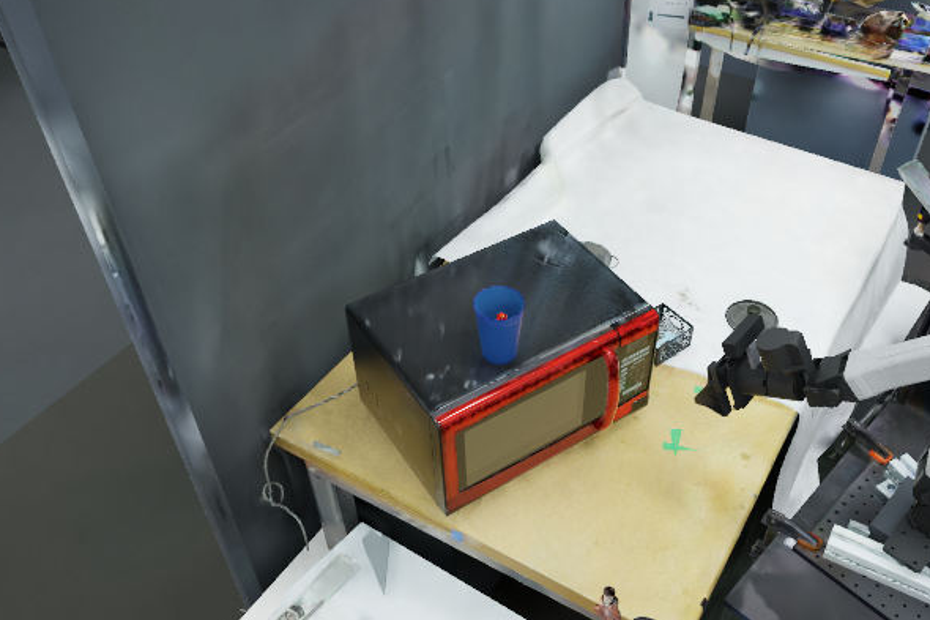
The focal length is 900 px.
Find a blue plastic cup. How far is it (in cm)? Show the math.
Position in the image: (487, 302)
Endpoints: (498, 285), (498, 364)
Size in pixels = 364 − 285 = 79 px
Real size ≈ 13.6 cm
Depth = focal length × real size / size in pixels = 900 × 13.6 / 79 = 154.9 cm
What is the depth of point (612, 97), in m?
2.675
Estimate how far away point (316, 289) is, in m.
1.830
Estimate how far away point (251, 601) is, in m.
2.027
